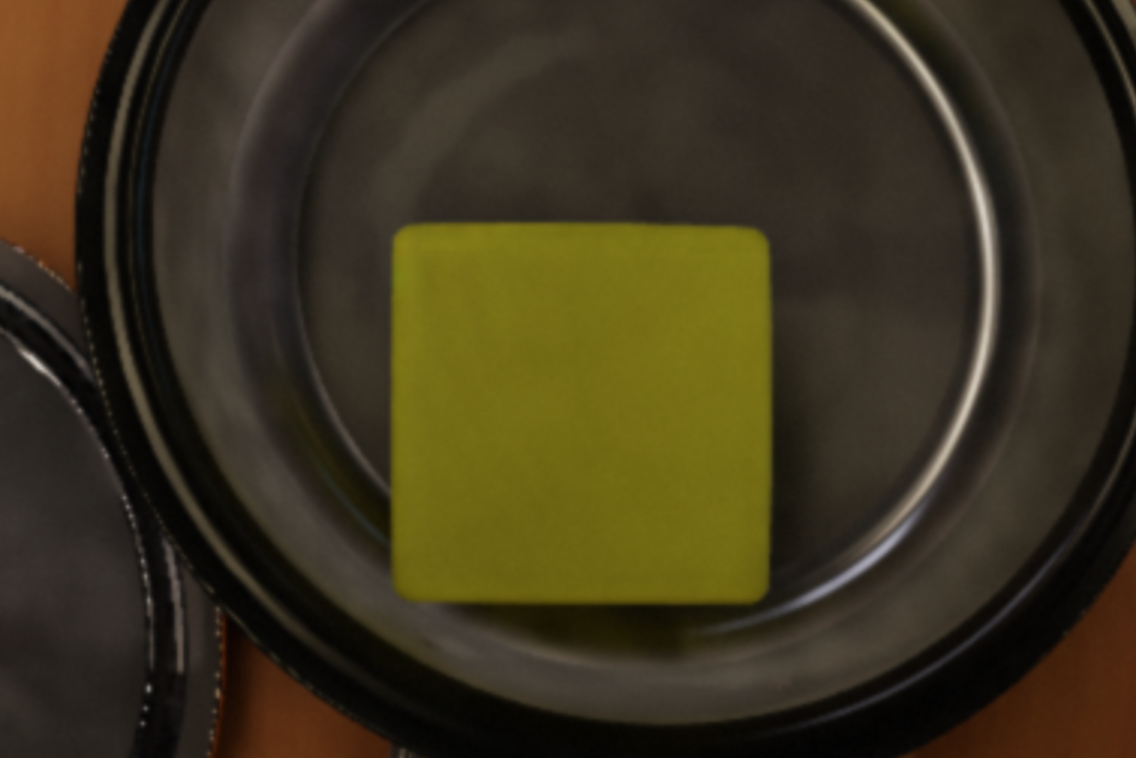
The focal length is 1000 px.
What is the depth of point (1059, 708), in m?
0.104
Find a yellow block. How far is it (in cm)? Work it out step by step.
Location: (626, 401)
Edge pixels: (391, 413), (772, 413)
Span in pixels = 772 − 391 = 381 px
Actual span ≈ 2.9 cm
Depth = focal length × actual span / span in pixels = 1000 × 2.9 / 381 = 7.6 cm
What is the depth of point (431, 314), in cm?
7.4
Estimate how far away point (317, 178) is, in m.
0.104
